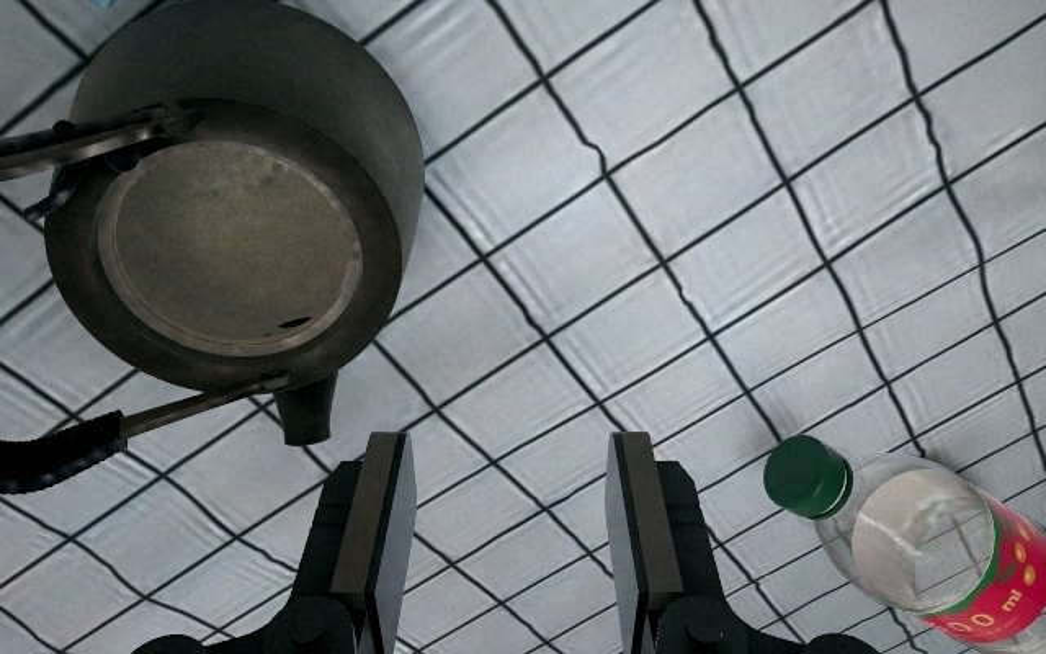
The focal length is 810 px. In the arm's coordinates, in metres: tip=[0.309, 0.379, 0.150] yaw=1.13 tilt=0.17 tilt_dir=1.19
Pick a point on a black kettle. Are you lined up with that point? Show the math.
Black kettle: pixel (239, 283)
Where the gripper would land: (449, 199)
Offset right in the image ≈ -0.066 m
Offset up in the image ≈ -0.021 m
Image right, in the arm's axes = (cos(yaw), sin(yaw)) = (cos(1.13), sin(1.13)) = (0.427, 0.904)
Image up, in the arm's axes = (-sin(yaw), cos(yaw)) = (-0.904, 0.427)
Move = offset right × image right + offset up × image up = -0.066 × (0.427, 0.904) + (-0.021) × (-0.904, 0.427) = (-0.009, -0.069) m
Target = tip + move = (0.309, 0.379) + (-0.009, -0.069) = (0.300, 0.310) m
Distance to move = √((-0.009)² + (-0.069)²) = 0.070 m
Lined up (within 0.02 m)? 0.070 ≥ 0.02, so no
